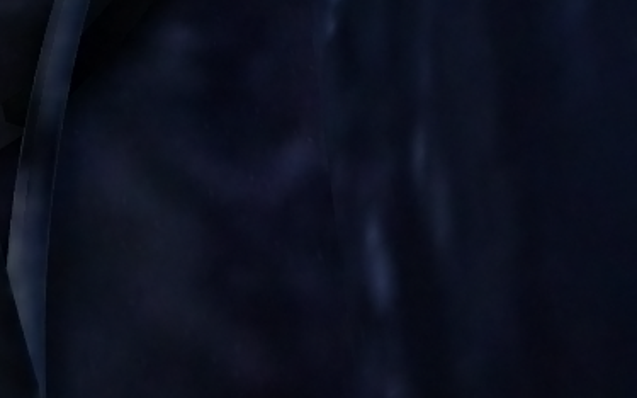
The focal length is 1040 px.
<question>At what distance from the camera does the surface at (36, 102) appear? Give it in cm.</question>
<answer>23.2</answer>
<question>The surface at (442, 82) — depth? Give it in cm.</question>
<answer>25.3</answer>
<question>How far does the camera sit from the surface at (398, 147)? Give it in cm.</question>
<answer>26.4</answer>
